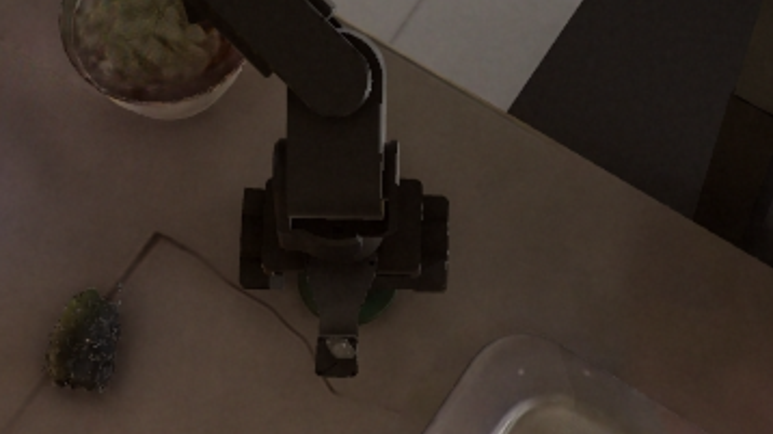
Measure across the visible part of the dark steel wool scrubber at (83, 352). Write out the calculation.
True span ~ 7.0 cm
Edges: (75, 390), (97, 290)
Span in pixels = sqrt((97 - 75)**2 + (390 - 290)**2) = 102 px
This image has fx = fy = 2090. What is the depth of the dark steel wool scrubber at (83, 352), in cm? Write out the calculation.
Depth = focal length * true span / span in pixels = 2090 * 7.0 / 102 = 143.4 cm
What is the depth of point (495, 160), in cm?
147.8
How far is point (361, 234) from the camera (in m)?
1.293
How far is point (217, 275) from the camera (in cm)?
145.7
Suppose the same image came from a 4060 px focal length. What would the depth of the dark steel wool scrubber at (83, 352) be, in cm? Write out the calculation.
Depth = focal length * true span / span in pixels = 4060 * 7.0 / 102 = 278.6 cm
